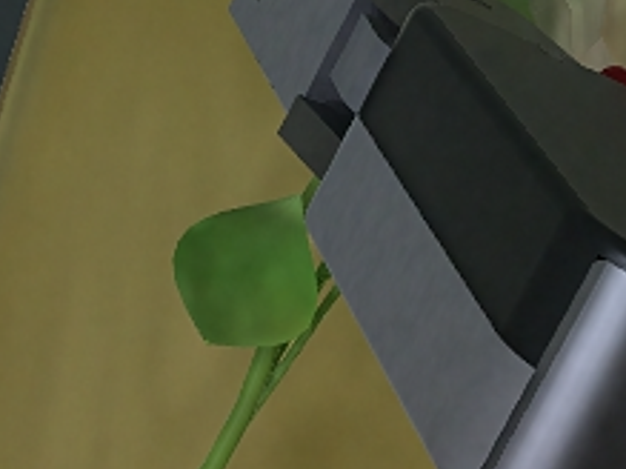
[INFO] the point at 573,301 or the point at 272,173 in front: point at 573,301
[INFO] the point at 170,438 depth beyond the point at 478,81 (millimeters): 304
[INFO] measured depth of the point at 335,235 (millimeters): 475
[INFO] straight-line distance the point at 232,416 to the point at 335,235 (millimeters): 162
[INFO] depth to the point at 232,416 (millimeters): 631
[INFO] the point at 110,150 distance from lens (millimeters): 768
